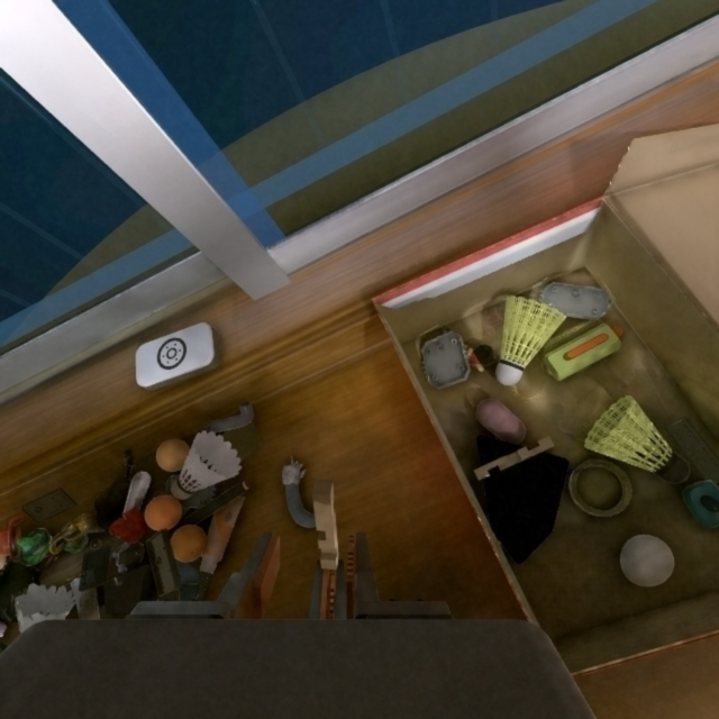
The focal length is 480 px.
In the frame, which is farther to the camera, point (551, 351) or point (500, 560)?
point (551, 351)

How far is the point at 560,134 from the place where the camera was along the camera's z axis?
46.3cm

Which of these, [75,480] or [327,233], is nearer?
[327,233]

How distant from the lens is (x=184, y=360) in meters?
0.494

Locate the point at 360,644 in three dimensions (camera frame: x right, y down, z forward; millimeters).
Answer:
(0, 67, 112)

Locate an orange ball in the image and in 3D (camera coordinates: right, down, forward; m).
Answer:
(167, 511), at (-0.210, 0.167, 0.522)

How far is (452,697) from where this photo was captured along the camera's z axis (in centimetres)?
9.7

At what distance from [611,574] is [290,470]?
0.321m

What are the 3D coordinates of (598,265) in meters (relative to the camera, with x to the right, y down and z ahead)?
(0.242, -0.095, 0.484)

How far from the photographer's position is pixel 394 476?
1.646ft

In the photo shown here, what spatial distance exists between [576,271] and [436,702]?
0.503m

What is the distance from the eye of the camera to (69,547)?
0.558 metres

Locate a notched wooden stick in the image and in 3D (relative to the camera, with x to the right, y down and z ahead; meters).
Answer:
(328, 542), at (-0.017, 0.101, 0.264)

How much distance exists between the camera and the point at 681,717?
0.374 meters

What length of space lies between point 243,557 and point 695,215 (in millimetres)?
546

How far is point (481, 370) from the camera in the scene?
499 millimetres

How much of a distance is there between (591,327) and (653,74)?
236 millimetres

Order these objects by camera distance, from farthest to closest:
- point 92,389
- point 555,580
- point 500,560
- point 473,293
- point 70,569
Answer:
point 70,569 > point 92,389 > point 473,293 > point 555,580 > point 500,560

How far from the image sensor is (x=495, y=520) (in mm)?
422
